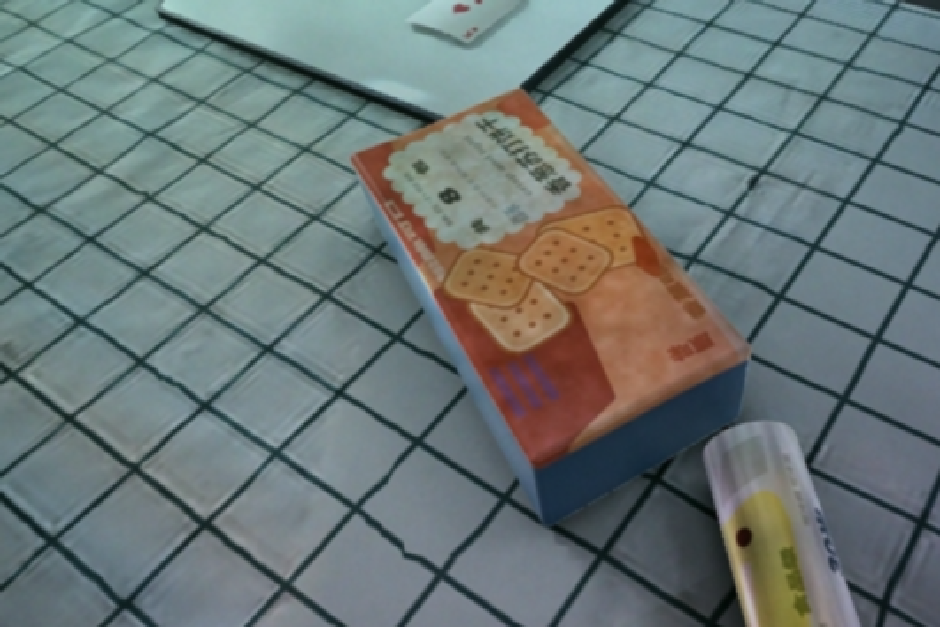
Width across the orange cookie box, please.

101 millimetres

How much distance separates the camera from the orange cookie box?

354 millimetres

